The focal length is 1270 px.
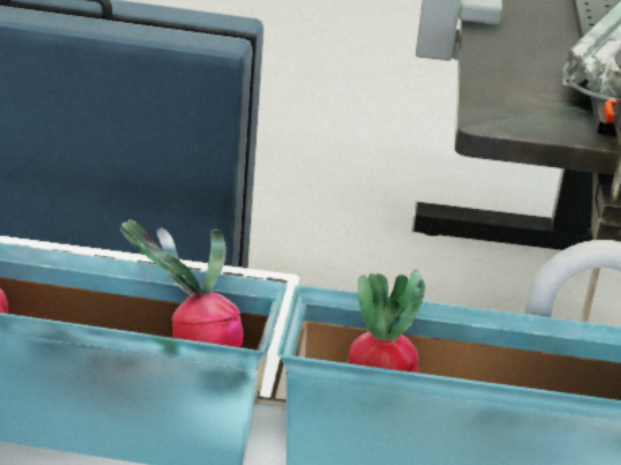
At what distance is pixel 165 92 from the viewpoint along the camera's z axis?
165.3cm

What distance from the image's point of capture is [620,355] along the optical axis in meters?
0.908

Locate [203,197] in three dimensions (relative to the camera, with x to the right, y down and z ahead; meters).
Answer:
(-0.144, -0.047, 1.718)

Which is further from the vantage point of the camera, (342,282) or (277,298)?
(342,282)

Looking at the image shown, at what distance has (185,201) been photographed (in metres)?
1.725

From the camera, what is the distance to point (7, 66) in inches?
65.83

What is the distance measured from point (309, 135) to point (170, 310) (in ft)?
6.511

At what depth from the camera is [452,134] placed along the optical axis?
2.967 metres

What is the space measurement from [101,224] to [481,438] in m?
1.003

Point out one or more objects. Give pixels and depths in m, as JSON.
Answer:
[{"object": "light blue planter", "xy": [519, 384], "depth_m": 0.922}, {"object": "red radish", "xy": [219, 314], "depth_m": 0.880}, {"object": "grey faucet", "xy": [570, 264], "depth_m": 0.904}]

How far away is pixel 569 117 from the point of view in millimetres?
1310

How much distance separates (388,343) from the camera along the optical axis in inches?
33.98

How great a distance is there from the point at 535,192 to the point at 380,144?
0.371 m

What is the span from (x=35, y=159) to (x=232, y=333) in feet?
3.018

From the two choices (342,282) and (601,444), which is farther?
(342,282)

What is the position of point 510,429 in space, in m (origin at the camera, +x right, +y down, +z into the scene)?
(0.135, 0.132, 0.851)

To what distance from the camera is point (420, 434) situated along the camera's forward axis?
86.3cm
